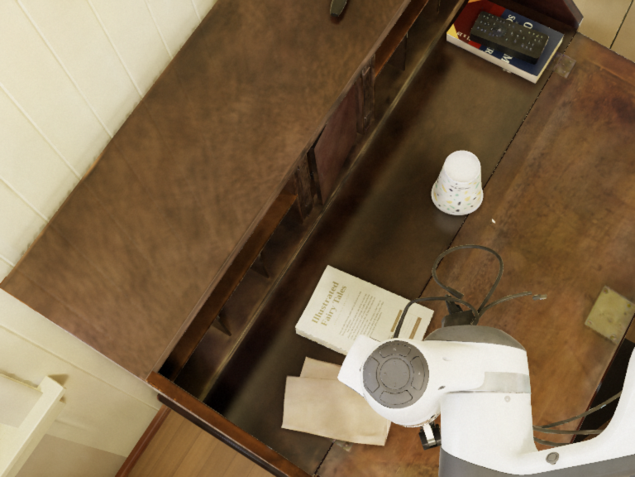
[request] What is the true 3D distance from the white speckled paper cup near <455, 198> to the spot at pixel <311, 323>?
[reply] 0.3 m
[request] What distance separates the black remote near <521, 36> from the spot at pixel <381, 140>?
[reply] 0.3 m
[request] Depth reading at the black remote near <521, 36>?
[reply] 1.5 m
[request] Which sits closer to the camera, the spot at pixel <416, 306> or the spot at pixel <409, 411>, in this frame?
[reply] The spot at pixel <409, 411>
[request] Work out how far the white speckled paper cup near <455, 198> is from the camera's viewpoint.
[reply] 1.3 m
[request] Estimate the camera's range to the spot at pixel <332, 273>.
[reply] 1.4 m
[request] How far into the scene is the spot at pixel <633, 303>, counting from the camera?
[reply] 1.4 m
